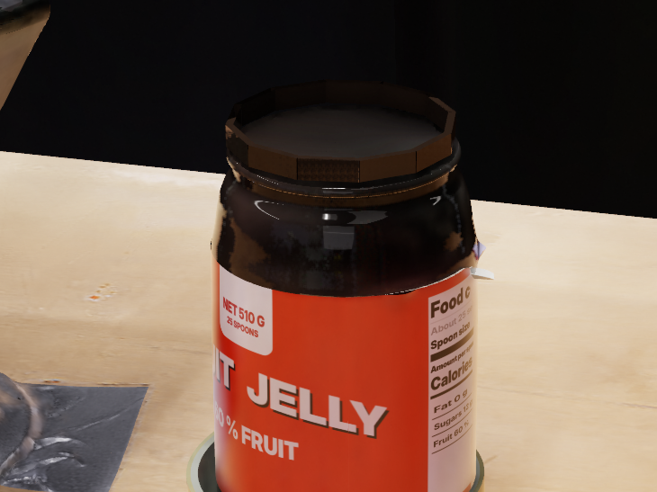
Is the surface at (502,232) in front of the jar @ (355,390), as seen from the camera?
No.
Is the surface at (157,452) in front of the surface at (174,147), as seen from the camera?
Yes.
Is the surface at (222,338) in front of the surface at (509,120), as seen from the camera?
Yes.
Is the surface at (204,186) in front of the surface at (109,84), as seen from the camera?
Yes.
